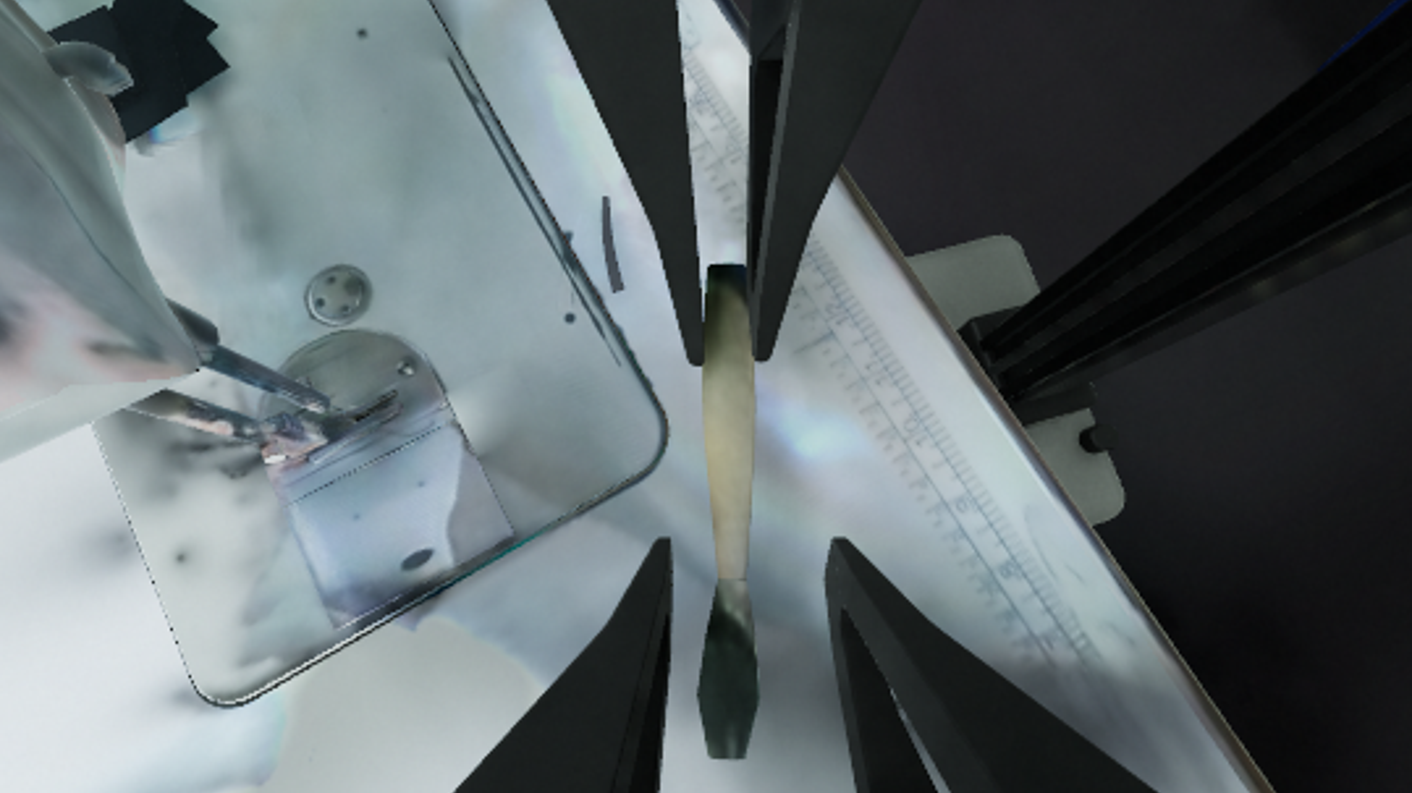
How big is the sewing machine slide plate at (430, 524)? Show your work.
Physical size ≈ 6.4 cm
Edges: (308, 570), (487, 478)
Size in the image = √((487 - 308)² + (570 - 478)²) = 201 px
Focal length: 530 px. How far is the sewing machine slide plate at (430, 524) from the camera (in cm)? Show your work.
Distance = focal length · physical size / size in the image = 530 · 6.4 / 201 = 16.9 cm
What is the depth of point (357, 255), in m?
0.20
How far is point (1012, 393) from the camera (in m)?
0.66
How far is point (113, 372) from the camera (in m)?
0.09
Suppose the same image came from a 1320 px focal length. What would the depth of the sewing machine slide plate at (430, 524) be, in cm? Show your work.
Distance = focal length · physical size / size in the image = 1320 · 6.4 / 201 = 42.0 cm
